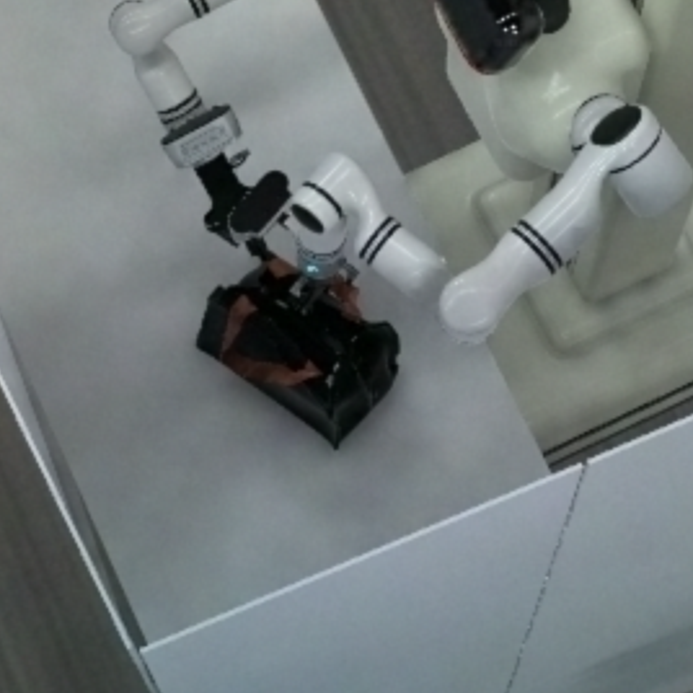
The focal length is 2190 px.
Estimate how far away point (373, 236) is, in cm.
245.5
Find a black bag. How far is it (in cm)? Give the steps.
Pixel: (277, 371)
Edge pixels: (231, 284), (385, 396)
Apparent size = √((385 - 231)² + (396 - 284)²) = 190 px
Real size ≈ 26.4 cm
Depth = focal length · real size / apparent size = 2190 · 26.4 / 190 = 304.3 cm
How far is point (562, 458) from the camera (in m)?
3.66
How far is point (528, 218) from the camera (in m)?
2.45
